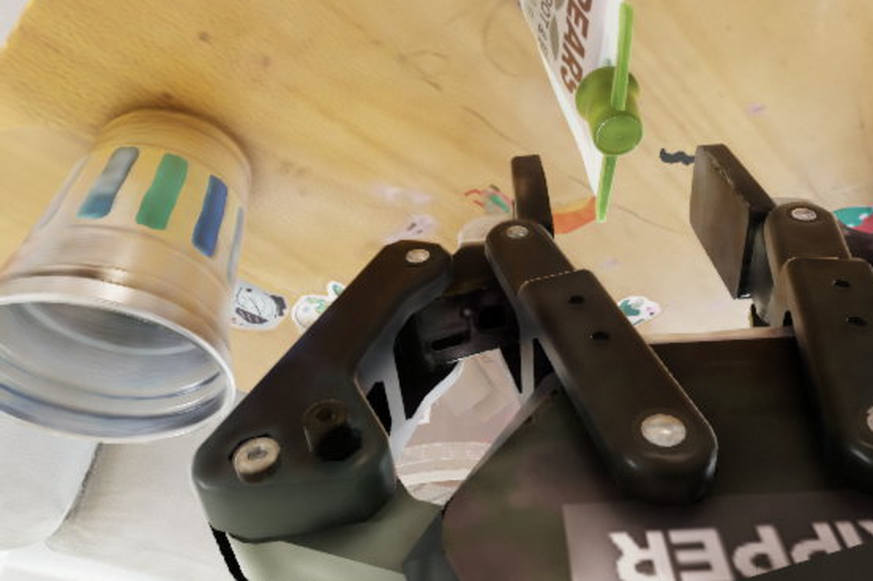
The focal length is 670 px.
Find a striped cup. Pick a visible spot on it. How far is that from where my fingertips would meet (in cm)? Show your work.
Where the fingertips would meet: pixel (613, 184), depth ≈ 16.8 cm
Striped cup: pixel (147, 302), depth ≈ 22.5 cm
Ahead = object depth - fingertip depth = 22.5 - 16.8 = 5.7 cm
Right of the fingertips ≈ -14.8 cm
Down from the fingertips ≈ 3.2 cm
Straight-line distance = √(ahead² + right² + down²) = √(5.7² + (-14.8)² + 3.2²) = 16.2 cm
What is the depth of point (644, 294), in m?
0.428
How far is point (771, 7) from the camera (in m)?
0.285
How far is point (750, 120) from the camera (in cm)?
32.9
